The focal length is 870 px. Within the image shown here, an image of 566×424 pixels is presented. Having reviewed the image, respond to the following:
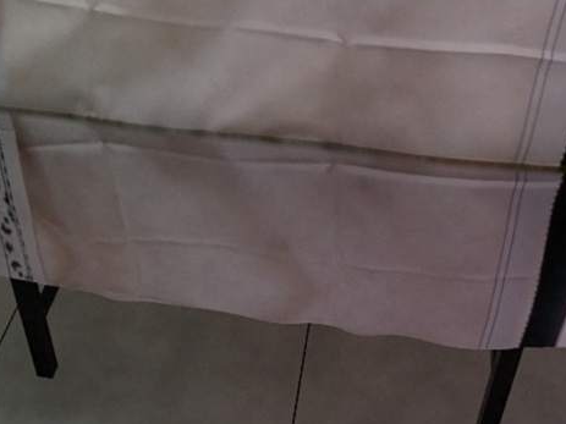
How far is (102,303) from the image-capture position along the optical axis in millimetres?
1959

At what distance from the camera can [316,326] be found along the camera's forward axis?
1923mm

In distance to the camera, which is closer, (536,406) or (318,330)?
(536,406)

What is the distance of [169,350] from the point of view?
6.135 feet

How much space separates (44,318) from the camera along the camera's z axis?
1.716 metres

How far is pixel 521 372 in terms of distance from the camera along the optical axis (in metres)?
1.848

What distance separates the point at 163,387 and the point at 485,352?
68.5 cm

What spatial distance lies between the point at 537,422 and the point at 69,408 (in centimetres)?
93.3

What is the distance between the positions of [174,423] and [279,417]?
20.9 cm

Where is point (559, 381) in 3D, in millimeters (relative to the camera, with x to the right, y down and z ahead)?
(569, 349, 1832)

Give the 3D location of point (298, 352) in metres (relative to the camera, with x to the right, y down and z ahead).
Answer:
(0.033, 0.298, 1.872)

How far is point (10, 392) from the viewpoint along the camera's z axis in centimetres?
178.4

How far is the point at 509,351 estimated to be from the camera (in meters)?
1.531

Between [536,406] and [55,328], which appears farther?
[55,328]

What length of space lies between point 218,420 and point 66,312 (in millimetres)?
445

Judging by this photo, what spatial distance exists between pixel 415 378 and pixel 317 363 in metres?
0.204

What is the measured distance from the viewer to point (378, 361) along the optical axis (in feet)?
6.104

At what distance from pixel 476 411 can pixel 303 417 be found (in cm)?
34.6

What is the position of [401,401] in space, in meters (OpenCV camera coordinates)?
(0.239, 0.382, 1.790)

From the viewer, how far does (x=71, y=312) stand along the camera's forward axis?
1.939 m
